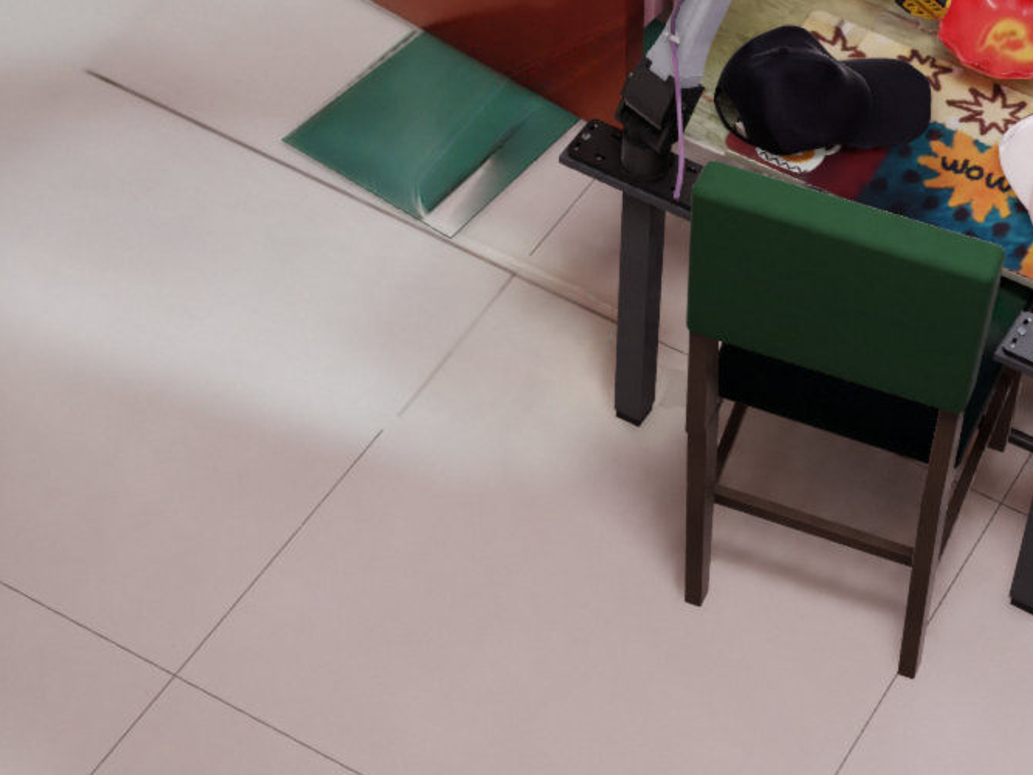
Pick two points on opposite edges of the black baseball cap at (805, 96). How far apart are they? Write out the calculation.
Real size ≈ 27.6 cm
Endpoints: (722, 69), (921, 135)
Size in pixels = √((921 − 722)² + (135 − 69)²) = 210 px
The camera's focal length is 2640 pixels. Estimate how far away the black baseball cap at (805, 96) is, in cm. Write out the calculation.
Depth = focal length × real size / size in pixels = 2640 × 27.6 / 210 = 347.0 cm
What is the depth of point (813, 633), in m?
3.522
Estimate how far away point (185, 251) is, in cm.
385.2
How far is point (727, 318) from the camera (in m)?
3.073
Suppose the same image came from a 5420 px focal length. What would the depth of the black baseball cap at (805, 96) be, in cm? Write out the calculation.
Depth = focal length × real size / size in pixels = 5420 × 27.6 / 210 = 712.3 cm
